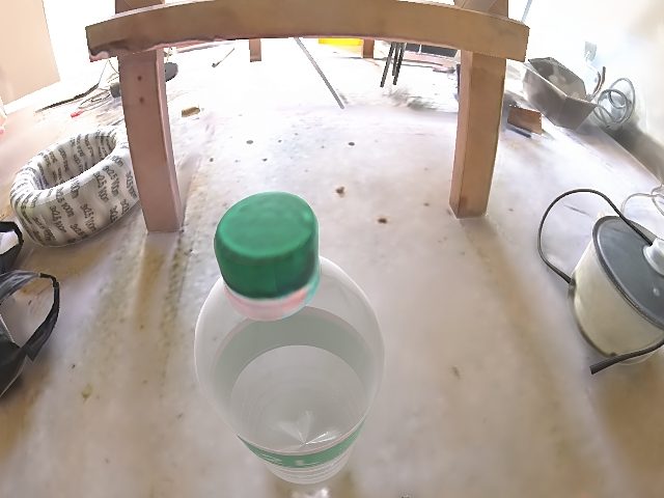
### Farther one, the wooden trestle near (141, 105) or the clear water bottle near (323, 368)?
The wooden trestle

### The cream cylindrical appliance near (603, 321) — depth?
314 mm

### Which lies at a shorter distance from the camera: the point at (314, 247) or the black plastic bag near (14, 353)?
The point at (314, 247)

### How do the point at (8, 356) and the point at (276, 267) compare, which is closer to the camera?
The point at (276, 267)

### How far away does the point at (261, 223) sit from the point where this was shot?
91 mm

